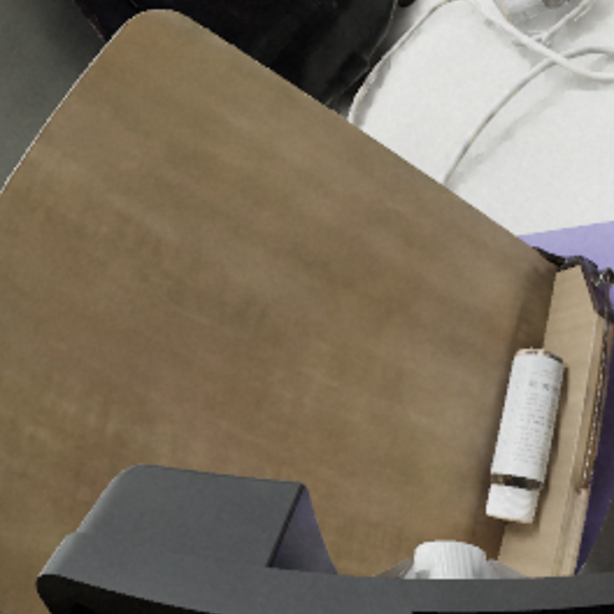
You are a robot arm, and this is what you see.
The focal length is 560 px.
Input: How much distance separates the camera from point (463, 559), in m?
Output: The depth is 0.141 m.
Input: Let me know whether the small bottle at (505, 494) is farther from the camera than 0.1 m.
Output: Yes.
Input: Is point (252, 431) in excess of 0.1 m from the lens?
Output: Yes.
Input: Compare the depth of point (50, 363) and point (245, 61); which is closer to the camera?
Output: That would be point (50, 363).
Input: Point (80, 163) is how far from the camera, in m?
Output: About 0.187 m.
